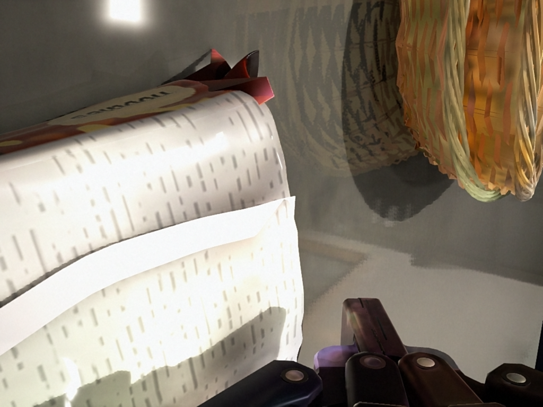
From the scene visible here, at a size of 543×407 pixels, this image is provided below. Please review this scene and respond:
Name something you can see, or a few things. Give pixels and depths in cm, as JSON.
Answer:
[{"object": "wicker basket", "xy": [427, 53], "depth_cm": 27.1}]

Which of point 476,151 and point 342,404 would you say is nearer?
point 342,404

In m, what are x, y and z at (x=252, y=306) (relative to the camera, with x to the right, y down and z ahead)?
(-0.006, 0.032, 0.170)

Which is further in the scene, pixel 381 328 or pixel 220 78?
pixel 220 78

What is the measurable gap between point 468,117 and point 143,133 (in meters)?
0.19

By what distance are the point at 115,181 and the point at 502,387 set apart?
0.10 metres

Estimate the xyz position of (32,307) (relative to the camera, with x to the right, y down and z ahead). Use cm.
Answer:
(-5.2, 2.3, 11.8)

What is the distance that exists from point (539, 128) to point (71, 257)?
348mm

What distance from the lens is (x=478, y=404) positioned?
0.10 m

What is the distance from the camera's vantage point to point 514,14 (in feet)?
0.78

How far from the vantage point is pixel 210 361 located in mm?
164

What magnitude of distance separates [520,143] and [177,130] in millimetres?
180

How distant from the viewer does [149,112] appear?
14.8 centimetres

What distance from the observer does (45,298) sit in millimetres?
120

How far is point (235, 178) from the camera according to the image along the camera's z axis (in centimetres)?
15.4

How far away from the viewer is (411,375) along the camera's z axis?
0.12m

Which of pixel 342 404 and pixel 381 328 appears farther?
pixel 381 328

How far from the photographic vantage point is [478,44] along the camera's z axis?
25.4 centimetres
